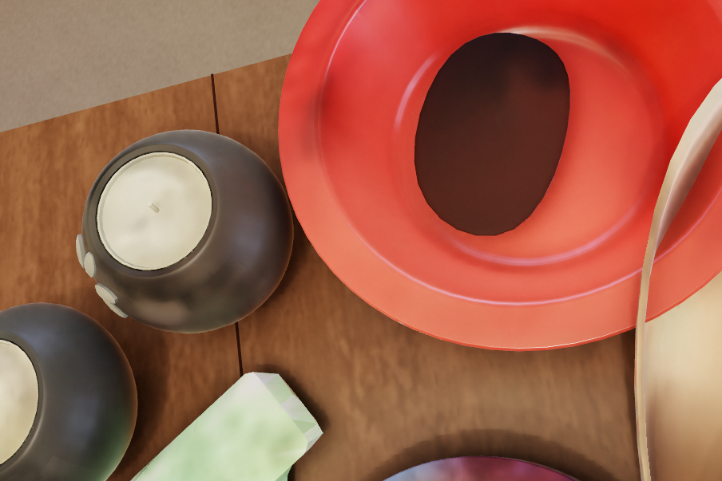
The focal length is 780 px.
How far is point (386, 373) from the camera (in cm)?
25.5
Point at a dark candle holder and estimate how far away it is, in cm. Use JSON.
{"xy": [244, 278], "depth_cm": 23.4}
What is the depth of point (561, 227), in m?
0.254
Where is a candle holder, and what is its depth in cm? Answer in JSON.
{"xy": [158, 209], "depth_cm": 23.6}
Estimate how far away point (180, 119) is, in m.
0.306
